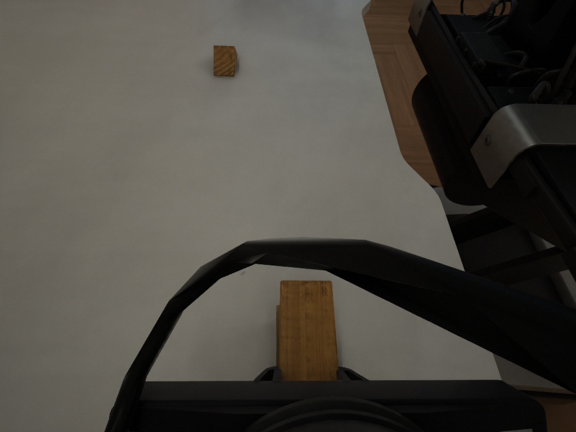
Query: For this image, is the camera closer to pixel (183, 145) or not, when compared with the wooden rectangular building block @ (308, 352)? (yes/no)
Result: No.
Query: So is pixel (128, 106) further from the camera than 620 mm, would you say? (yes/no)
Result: No.
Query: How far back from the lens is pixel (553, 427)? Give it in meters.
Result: 0.861 m.
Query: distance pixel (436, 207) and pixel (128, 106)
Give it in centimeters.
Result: 32.9 cm.
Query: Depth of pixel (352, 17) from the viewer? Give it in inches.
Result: 19.8 in.
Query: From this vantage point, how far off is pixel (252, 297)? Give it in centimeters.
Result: 24.5 cm.
